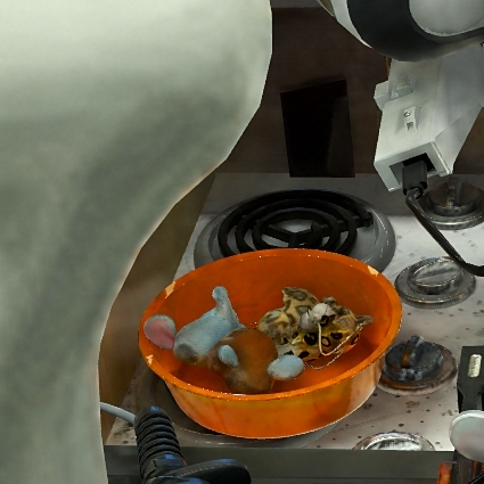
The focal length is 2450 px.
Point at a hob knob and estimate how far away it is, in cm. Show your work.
Pixel: (423, 272)
Opposite edges: (407, 275), (464, 275)
Size in pixels = 464 - 407 = 57 px
Actual size ≈ 3.7 cm
Distance from the camera = focal length * actual size / size in pixels = 2450 * 3.7 / 57 = 159.0 cm
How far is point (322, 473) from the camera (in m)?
1.21
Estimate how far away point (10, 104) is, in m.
0.70
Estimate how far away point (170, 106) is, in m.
0.71
